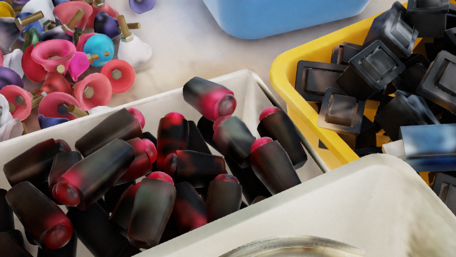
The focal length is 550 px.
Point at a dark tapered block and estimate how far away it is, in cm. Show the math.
Location: (143, 225)
Edges: (143, 248), (160, 171)
Size in pixels = sqrt((160 - 143)^2 + (248 - 171)^2) = 79 px
True size: about 3.4 cm
Distance from the camera = focal length * true size / size in pixels = 550 * 3.4 / 79 = 23.7 cm
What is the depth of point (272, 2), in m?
0.356
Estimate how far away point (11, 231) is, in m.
0.252
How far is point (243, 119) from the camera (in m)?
0.341
